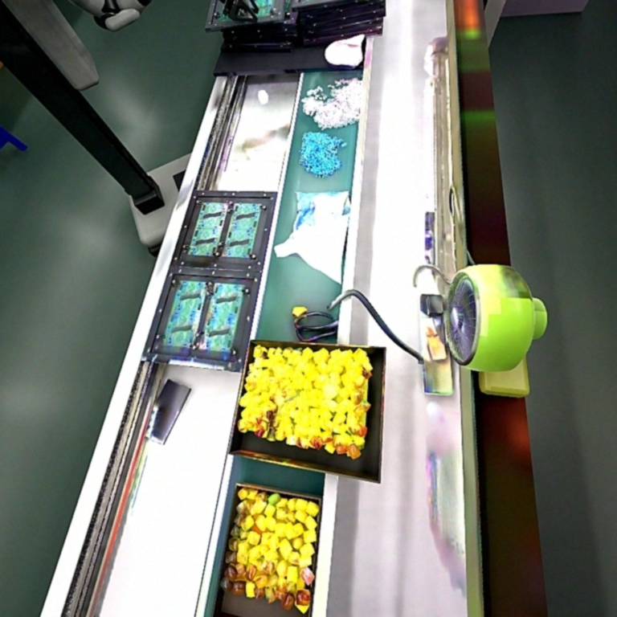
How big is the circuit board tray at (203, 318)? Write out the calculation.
Physical size: about 25.9 cm
Opposite edges: (191, 367), (210, 269)
Size in pixels = sqrt((210 - 191)^2 + (367 - 269)^2) = 100 px
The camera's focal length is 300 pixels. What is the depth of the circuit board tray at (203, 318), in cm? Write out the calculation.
Distance from the camera = focal length * physical size / size in pixels = 300 * 25.9 / 100 = 77.7 cm
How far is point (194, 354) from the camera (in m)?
0.74
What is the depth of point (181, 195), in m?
0.91
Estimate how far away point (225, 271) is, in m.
0.80
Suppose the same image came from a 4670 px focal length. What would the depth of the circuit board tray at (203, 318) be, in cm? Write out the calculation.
Distance from the camera = focal length * physical size / size in pixels = 4670 * 25.9 / 100 = 1209.5 cm
